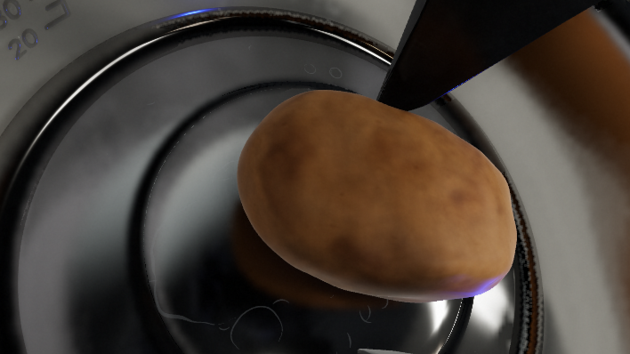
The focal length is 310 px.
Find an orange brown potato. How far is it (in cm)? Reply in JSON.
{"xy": [336, 177], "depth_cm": 7.3}
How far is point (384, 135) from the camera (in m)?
0.078
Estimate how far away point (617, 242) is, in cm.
12.0
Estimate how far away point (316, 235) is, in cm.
7.1
